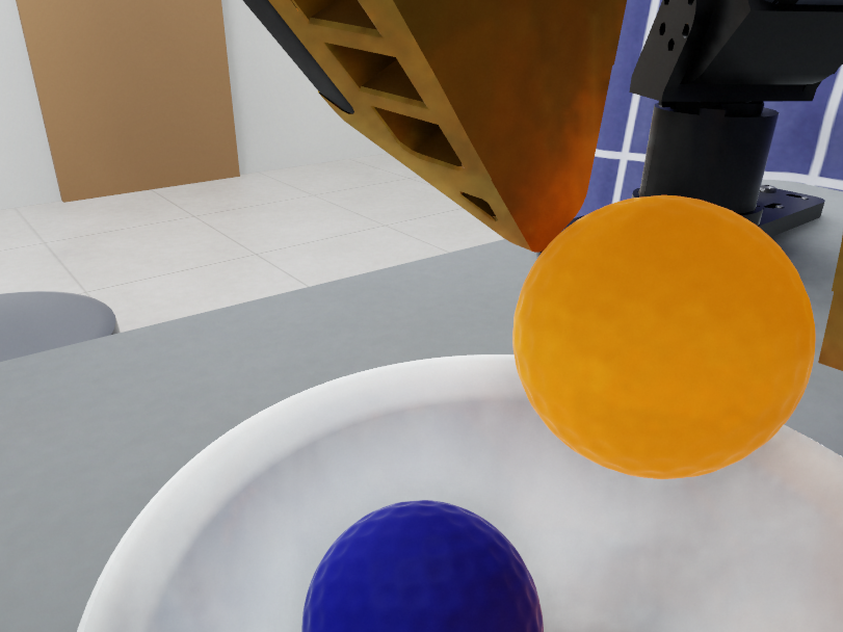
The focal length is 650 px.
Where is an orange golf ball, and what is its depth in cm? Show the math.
Pixel: (697, 294)
Opposite edges: (521, 290), (806, 384)
Span in pixels = √((806 − 521)² + (384 − 290)²) = 300 px
Real span ≈ 3.5 cm
Depth = focal length × real span ÷ span in pixels = 650 × 3.5 ÷ 300 = 7.6 cm
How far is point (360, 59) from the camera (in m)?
0.08
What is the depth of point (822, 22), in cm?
27.7
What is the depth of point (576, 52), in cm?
8.4
